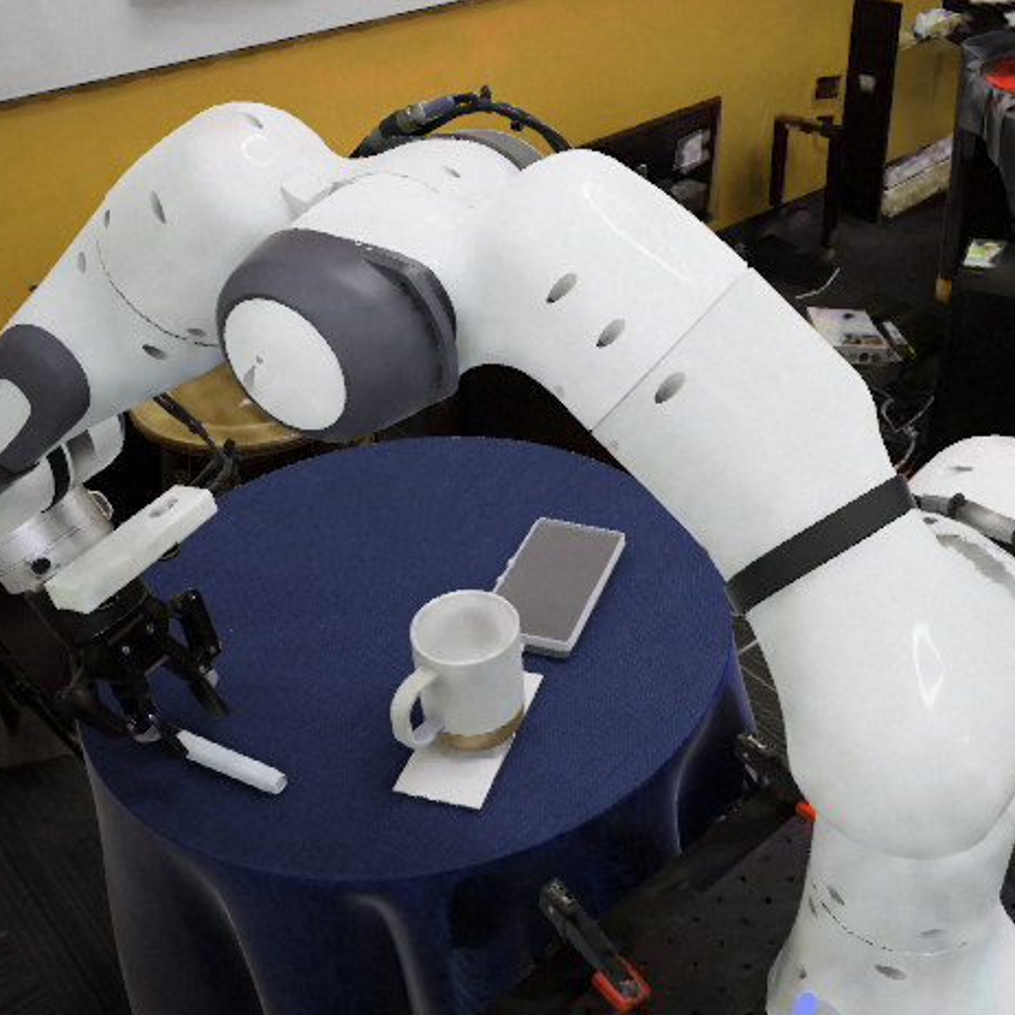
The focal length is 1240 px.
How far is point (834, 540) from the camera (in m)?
0.54
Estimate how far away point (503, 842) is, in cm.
97.3
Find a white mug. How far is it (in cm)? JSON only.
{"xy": [470, 656], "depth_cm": 107.2}
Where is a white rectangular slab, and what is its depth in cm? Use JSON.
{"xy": [432, 774], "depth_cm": 102.0}
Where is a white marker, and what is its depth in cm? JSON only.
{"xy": [191, 742], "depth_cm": 103.1}
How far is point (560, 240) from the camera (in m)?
0.54
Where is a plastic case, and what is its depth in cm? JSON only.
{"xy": [577, 577], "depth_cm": 119.4}
